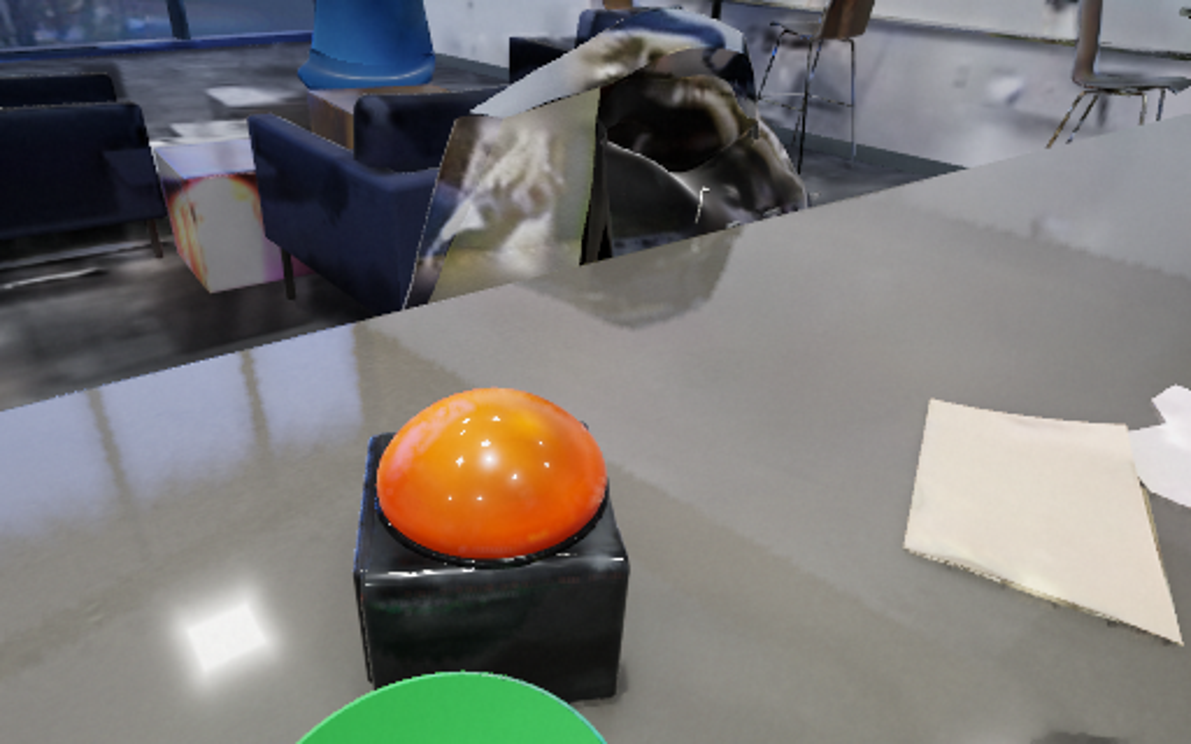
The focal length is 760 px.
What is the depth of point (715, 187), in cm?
94.1
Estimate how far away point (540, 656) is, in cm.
29.8
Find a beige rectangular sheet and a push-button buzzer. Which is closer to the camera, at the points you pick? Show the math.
Beige rectangular sheet: pixel (968, 505), depth ≈ 44.4 cm
Push-button buzzer: pixel (487, 566), depth ≈ 27.5 cm
Depths: 27.5 < 44.4
Closer to the camera: push-button buzzer
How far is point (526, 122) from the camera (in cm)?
84.4
